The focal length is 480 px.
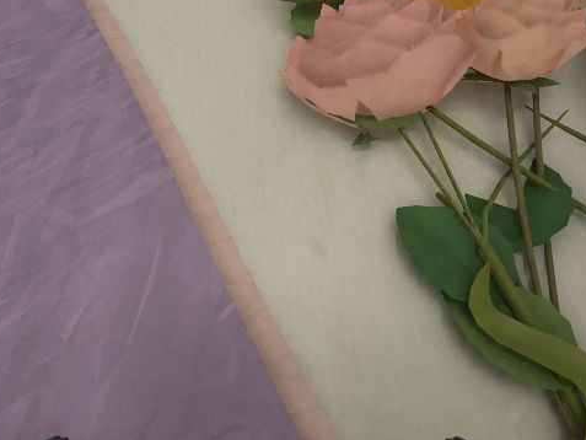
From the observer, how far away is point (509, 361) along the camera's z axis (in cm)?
17.9

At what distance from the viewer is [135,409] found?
175mm

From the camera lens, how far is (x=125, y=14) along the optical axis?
0.294m

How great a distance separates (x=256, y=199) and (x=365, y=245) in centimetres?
5.5

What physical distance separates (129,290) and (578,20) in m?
0.219

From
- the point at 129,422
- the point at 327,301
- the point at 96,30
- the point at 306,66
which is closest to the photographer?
the point at 129,422

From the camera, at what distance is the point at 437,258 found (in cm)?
20.5

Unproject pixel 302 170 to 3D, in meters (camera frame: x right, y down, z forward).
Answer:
(0.004, -0.024, 0.235)

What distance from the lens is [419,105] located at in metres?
0.234

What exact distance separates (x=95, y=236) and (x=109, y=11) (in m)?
0.161

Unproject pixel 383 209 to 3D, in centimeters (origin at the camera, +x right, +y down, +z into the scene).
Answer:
(4.1, -0.5, 22.5)

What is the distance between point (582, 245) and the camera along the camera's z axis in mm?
216

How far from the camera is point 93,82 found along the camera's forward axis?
259mm

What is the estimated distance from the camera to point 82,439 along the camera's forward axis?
0.169 metres

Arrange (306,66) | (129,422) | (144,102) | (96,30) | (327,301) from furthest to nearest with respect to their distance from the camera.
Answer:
(96,30) → (144,102) → (306,66) → (327,301) → (129,422)

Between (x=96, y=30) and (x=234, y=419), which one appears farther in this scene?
(x=96, y=30)

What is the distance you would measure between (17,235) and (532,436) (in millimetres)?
229

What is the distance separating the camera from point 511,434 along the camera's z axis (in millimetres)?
178

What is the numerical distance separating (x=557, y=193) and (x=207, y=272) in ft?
0.518

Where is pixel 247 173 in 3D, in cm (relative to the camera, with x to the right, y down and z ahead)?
(-2.3, -2.3, 23.4)

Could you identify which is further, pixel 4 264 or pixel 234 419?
pixel 4 264

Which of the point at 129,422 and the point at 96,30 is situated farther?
the point at 96,30

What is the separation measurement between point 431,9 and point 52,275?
0.219 m
